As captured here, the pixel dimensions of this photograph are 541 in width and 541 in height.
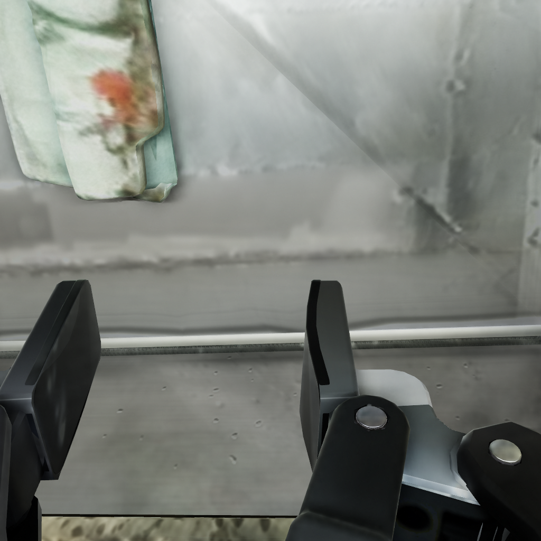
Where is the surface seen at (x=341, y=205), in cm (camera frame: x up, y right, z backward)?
(3.7, 4.1, -33.0)

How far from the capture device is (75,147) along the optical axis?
11.32 inches

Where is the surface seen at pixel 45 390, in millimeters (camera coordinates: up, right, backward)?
(-21, -39, -101)

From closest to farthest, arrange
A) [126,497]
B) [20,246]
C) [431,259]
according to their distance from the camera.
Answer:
[126,497]
[431,259]
[20,246]

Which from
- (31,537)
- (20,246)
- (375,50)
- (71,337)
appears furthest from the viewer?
(20,246)

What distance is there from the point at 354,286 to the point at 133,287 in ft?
0.453

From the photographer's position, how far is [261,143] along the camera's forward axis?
1.052 ft

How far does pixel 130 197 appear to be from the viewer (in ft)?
1.120

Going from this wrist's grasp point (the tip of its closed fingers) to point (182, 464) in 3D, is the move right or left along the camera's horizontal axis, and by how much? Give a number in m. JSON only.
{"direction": "left", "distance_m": 0.027}

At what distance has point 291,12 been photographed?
0.956ft

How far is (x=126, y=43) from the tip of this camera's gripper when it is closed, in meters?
0.188

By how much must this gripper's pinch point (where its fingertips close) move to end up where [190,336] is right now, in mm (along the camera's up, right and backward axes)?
(-33, -36, -241)

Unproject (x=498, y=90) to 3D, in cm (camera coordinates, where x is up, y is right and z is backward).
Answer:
(9.2, 11.6, -29.4)

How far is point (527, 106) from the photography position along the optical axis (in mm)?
296

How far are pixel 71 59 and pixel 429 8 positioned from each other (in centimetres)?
17.4

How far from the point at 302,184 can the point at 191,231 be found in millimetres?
73

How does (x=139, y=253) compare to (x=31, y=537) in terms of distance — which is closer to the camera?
(x=31, y=537)

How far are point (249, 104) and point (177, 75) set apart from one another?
4.1 centimetres

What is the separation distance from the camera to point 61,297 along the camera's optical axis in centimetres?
11.9

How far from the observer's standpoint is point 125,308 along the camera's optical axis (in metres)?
0.372

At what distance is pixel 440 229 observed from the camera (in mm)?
330

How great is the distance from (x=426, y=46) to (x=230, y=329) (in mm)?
199

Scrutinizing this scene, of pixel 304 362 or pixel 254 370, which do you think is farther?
pixel 254 370

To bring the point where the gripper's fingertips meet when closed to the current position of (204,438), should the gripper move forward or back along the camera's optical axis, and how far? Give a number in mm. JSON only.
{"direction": "forward", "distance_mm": 160}

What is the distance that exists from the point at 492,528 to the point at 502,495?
0.036 feet

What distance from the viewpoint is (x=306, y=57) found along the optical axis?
300 mm

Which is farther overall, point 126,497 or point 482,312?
point 482,312
